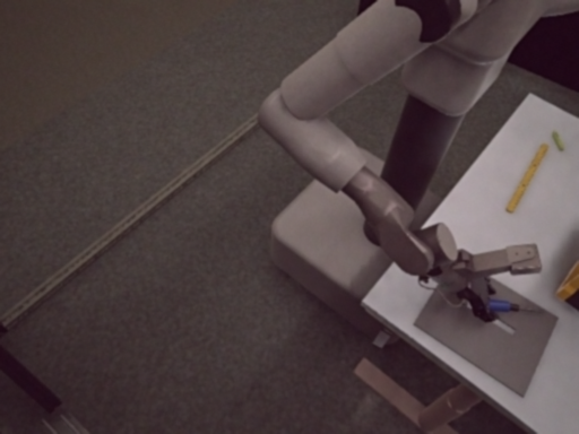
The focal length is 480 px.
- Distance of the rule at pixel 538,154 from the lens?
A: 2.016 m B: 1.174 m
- B
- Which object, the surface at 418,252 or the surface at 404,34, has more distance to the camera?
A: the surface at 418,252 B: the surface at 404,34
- A
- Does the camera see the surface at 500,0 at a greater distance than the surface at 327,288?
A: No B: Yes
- A
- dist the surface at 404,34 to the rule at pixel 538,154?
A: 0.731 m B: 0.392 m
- A
